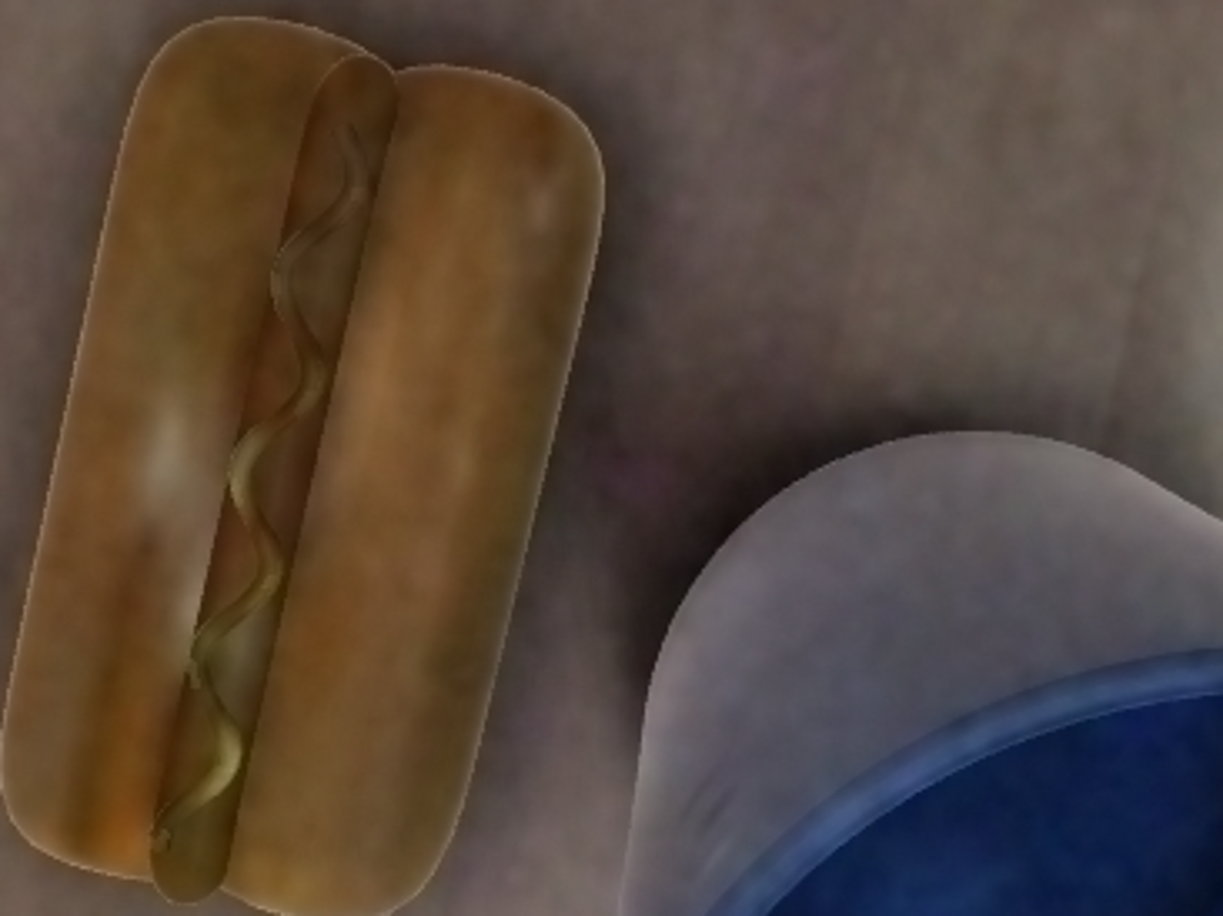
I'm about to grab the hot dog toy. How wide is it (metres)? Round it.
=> 0.05 meters
